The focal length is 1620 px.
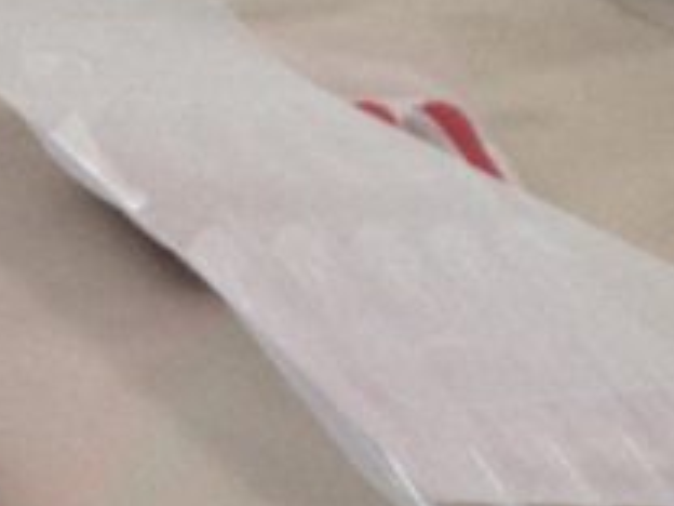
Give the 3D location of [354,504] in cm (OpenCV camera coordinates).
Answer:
(0.2, 3.4, 22.2)

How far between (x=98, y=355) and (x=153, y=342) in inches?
0.40

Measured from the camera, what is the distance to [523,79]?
0.380 m

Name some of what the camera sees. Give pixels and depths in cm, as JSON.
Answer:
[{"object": "translucent plastic bag", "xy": [452, 322], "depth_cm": 21.6}]

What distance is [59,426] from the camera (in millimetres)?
219

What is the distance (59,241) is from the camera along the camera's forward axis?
26.2cm

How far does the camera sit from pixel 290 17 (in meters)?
0.377

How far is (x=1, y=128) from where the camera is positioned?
292 millimetres

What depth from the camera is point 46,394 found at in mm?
225

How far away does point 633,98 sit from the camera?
0.387 meters

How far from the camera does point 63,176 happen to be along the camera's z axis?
282mm

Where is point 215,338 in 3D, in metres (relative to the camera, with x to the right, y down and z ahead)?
(-0.019, 0.013, 0.249)
